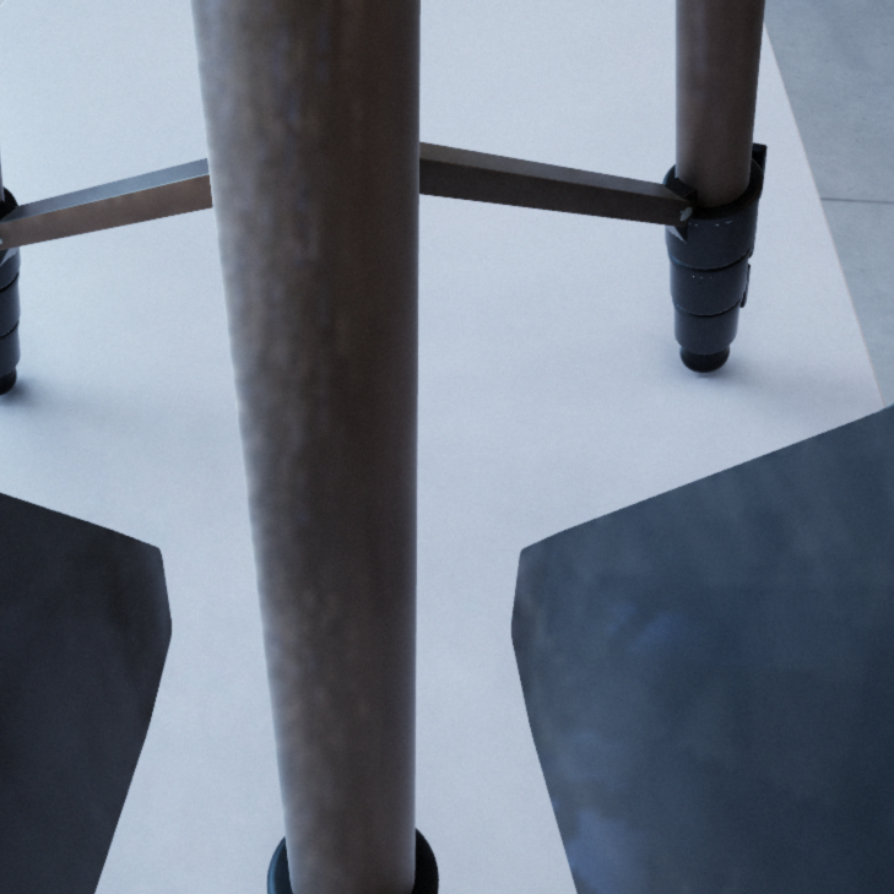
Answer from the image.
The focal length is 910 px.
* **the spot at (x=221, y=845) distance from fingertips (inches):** 5.9
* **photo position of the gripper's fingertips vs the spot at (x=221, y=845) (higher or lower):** higher
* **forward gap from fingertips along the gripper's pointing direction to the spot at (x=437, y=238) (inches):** 11.3
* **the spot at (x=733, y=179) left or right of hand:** right
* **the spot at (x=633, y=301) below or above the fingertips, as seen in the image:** above
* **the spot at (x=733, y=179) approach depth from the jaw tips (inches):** 6.5
